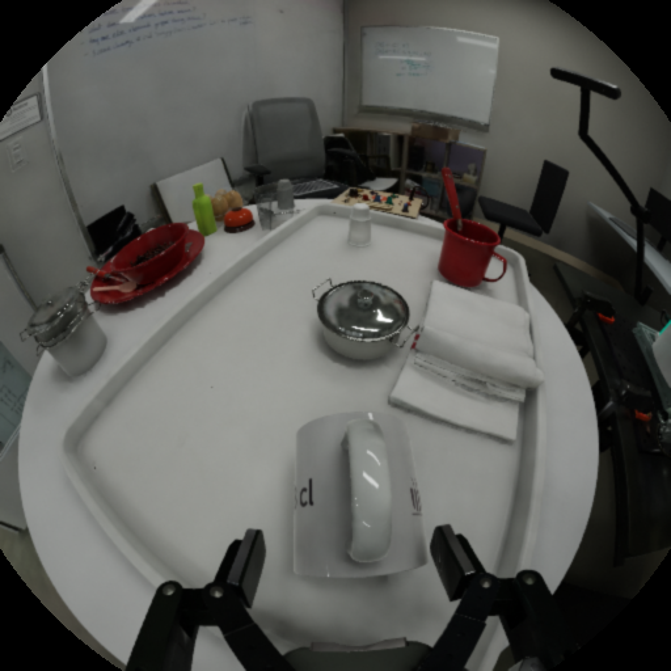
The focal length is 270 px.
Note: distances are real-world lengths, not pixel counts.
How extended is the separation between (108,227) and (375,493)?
52.92 inches

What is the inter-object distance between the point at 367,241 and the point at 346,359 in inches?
10.17

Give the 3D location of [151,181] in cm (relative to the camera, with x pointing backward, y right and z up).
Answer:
(-93.8, -86.4, 72.3)

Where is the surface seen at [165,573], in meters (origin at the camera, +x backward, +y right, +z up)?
(-0.121, -0.127, -0.179)

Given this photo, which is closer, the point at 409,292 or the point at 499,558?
the point at 499,558

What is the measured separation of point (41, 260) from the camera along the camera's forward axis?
1.950ft

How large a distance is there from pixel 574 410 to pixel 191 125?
1.706 m

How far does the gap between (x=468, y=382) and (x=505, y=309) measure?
12.7 centimetres

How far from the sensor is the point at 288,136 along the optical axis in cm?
140.7

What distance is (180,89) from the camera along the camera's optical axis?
2.564ft

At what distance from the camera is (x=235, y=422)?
0.235 m

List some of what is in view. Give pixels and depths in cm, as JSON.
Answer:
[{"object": "white mug", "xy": [342, 518], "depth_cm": 11.6}, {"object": "green bottle", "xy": [199, 205], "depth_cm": 46.9}, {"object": "silver pot lid", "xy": [364, 308], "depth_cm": 27.8}, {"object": "white folded cloth", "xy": [484, 353], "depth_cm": 24.5}, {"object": "office chair", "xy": [278, 147], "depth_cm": 140.1}]

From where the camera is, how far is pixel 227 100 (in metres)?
1.047

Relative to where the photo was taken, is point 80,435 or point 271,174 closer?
point 80,435

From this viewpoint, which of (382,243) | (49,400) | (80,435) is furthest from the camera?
(382,243)

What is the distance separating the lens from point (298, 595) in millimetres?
134

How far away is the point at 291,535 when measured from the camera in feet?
0.553

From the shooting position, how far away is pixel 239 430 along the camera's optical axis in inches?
9.04
